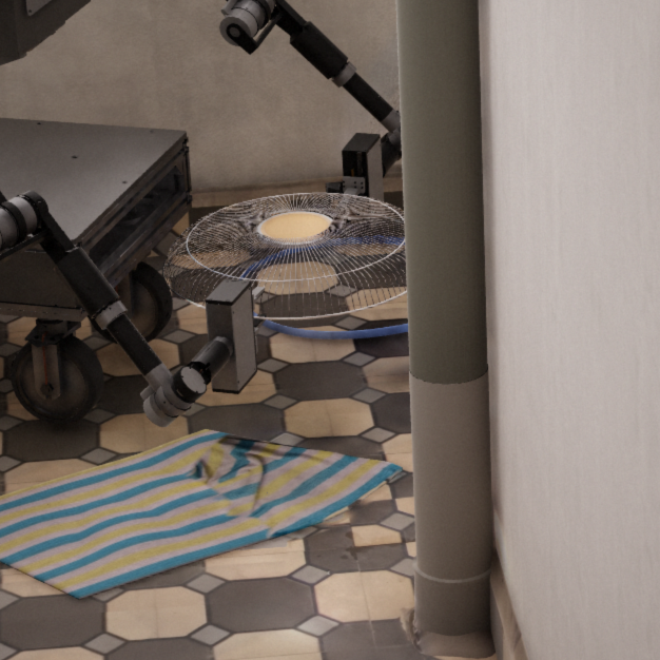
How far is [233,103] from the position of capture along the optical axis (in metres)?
5.296

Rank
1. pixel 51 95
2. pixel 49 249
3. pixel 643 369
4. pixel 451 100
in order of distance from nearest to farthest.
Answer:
1. pixel 643 369
2. pixel 451 100
3. pixel 49 249
4. pixel 51 95

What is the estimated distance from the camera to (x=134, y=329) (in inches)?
167.69

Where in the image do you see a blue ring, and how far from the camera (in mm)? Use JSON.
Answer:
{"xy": [390, 331], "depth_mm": 4991}

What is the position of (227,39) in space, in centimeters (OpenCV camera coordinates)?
(-17.7, -50.0, 496.6)

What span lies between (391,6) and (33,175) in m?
0.853

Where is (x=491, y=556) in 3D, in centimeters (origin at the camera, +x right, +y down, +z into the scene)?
(22.5, 31.5, 402.0)

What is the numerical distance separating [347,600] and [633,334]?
1.490 metres

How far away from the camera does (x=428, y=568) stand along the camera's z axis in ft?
13.134

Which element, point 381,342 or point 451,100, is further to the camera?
point 381,342

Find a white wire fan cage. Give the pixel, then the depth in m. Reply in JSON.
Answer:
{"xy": [285, 231], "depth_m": 4.634}

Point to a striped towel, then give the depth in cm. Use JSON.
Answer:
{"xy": [260, 485], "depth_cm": 448.7}

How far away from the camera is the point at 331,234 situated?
4.622 meters

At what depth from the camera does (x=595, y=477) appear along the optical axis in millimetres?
3055

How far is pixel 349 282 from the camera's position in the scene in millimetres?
5233

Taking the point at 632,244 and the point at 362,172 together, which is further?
the point at 362,172

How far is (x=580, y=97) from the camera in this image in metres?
2.955

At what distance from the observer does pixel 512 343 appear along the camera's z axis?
3.661 metres

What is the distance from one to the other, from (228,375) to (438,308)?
2.040 feet

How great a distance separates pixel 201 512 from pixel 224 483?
0.097 metres
